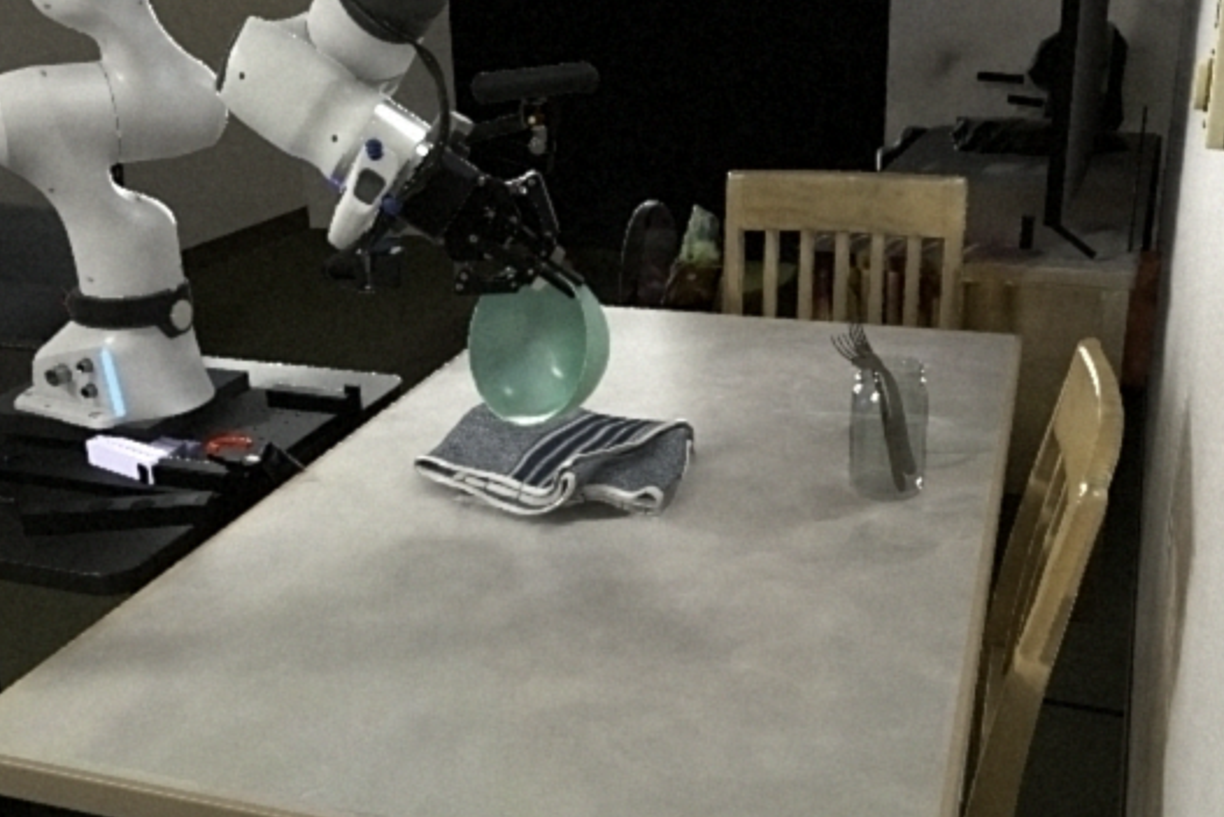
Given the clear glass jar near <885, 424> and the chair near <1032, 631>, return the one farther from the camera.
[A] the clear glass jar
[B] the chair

A

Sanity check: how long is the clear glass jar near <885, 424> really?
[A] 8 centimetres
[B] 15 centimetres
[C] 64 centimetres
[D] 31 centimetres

B

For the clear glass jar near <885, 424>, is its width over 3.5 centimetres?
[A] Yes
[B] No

A

